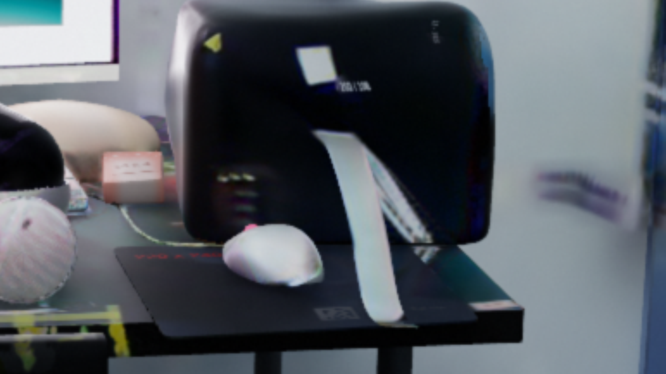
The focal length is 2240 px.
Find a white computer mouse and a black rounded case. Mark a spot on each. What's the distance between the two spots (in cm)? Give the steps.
White computer mouse: pixel (282, 245), depth ~ 165.4 cm
Black rounded case: pixel (373, 92), depth ~ 174.3 cm
Offset in the image plane ~ 13.6 cm
Depth offset = 174.3 - 165.4 = 8.9 cm
Straight-line distance = sqrt(offset in the image plane**2 + depth offset**2) = sqrt(13.6**2 + 8.9**2) = 16.3 cm
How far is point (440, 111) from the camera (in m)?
1.746
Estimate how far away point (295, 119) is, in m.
1.744
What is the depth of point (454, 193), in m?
1.760
